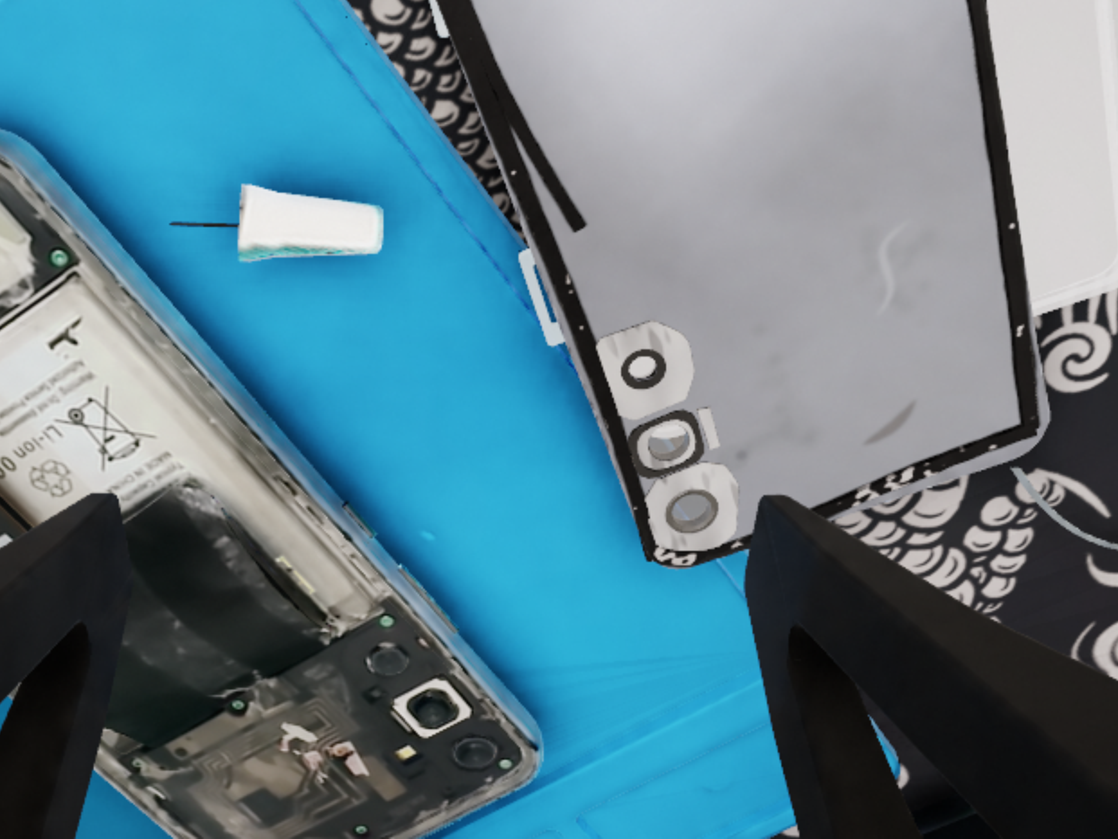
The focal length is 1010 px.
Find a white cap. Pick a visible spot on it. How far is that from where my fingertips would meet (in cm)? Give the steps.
Where the fingertips would meet: at (438, 535), depth ≈ 11.8 cm
White cap: at (278, 220), depth ≈ 15.2 cm
Forward = object depth - fingertip depth = 15.2 - 11.8 = 3.4 cm
Right of the fingertips ≈ -2.4 cm
Down from the fingertips ≈ -4.0 cm
Total distance = sqrt(forward^2 + right^2 + down^2) = sqrt(3.4^2 + (-2.4)^2 + (-4.0)^2) = 5.8 cm
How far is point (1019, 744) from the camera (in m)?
0.067
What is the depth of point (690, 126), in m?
0.147
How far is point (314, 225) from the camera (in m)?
0.153
